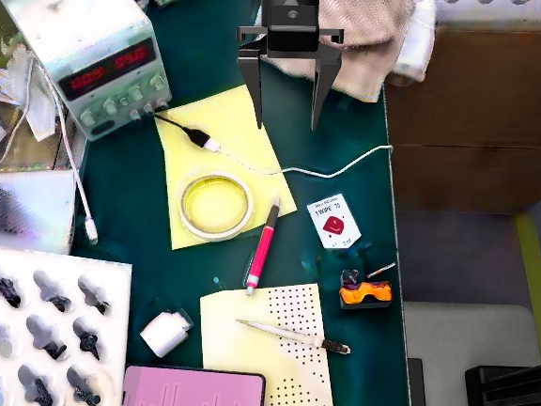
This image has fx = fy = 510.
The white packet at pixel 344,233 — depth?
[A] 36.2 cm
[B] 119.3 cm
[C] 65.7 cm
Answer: [C]
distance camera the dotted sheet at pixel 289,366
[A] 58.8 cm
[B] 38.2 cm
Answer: [A]
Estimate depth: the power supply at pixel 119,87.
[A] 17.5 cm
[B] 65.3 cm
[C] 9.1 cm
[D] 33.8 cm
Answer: [B]
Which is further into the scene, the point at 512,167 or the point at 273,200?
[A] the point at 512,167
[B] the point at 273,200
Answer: [A]
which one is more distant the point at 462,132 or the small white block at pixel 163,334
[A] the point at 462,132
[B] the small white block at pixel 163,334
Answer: [A]
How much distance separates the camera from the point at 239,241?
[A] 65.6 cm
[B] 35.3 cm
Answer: [A]
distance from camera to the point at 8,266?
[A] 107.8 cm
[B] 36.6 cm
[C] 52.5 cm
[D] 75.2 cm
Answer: [C]
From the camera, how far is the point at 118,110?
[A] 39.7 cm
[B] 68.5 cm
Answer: [B]
